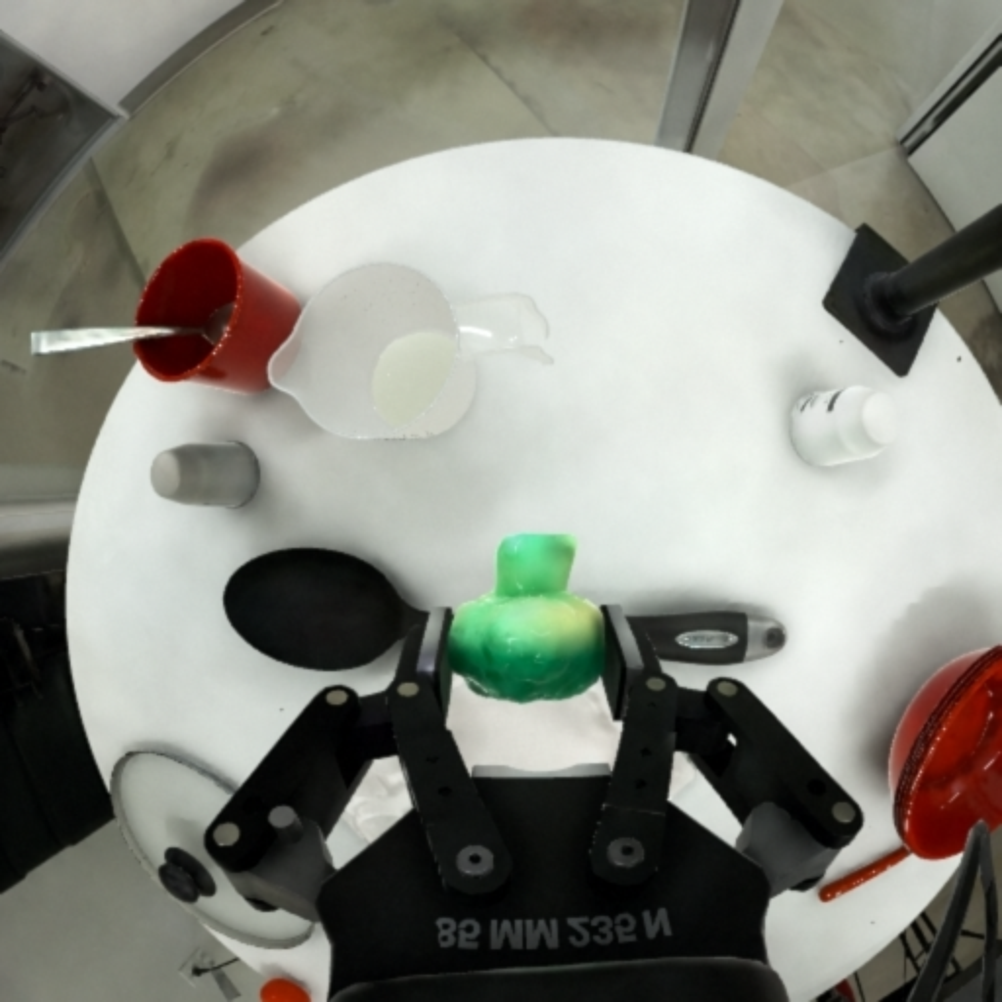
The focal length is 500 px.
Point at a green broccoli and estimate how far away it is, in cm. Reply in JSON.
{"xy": [486, 637], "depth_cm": 14.0}
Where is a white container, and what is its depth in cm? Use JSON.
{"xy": [862, 411], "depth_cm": 19.6}
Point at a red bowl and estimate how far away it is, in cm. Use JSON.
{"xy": [907, 746], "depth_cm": 21.7}
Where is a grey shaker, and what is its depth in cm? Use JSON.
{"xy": [188, 472], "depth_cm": 24.6}
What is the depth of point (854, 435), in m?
0.205
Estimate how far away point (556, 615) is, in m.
0.139
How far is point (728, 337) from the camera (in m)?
0.268
